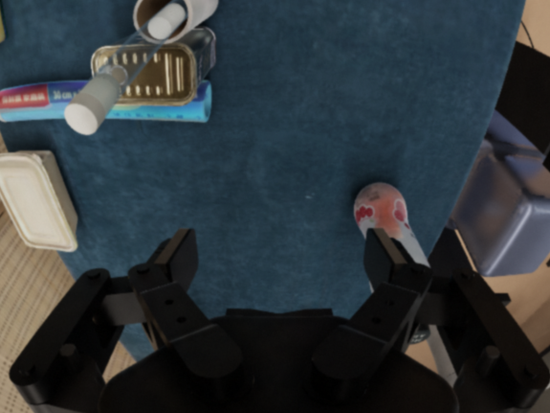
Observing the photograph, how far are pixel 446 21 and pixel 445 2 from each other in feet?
0.070

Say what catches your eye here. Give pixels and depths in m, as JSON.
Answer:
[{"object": "lidded food container", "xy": [63, 195], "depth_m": 0.407}, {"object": "transparent tube", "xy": [114, 84], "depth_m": 0.141}]

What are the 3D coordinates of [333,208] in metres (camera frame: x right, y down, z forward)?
(0.081, 0.003, 0.436)

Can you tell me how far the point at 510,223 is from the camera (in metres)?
0.446

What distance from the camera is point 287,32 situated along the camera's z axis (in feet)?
0.934

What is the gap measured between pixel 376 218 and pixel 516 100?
1.203 ft

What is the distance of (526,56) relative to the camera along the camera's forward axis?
1.255ft

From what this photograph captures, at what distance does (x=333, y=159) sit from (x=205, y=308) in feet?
1.371

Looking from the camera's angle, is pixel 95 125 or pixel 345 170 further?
pixel 345 170

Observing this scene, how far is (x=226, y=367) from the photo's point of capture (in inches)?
2.26

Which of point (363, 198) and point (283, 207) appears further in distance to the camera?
point (283, 207)

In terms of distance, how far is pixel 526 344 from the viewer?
0.201 feet

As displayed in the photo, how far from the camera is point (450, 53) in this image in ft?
0.934

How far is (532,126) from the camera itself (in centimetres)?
38.3

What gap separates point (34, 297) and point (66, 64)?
0.863m

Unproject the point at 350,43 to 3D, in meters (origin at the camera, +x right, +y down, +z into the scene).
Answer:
(0.078, -0.166, 0.290)

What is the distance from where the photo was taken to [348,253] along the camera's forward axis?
49.8 centimetres

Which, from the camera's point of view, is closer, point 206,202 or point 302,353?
point 302,353
